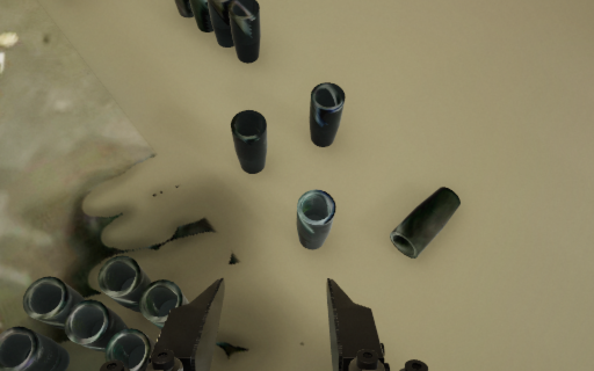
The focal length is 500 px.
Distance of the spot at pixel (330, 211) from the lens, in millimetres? approx. 310 millimetres
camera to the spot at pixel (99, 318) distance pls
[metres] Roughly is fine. approx. 0.30 metres
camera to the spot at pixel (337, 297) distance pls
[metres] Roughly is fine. approx. 0.18 metres
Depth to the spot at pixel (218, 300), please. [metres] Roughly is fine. approx. 0.19 metres
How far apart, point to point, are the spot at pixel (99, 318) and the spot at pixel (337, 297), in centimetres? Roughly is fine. approx. 18 centimetres
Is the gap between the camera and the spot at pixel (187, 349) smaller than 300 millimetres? yes
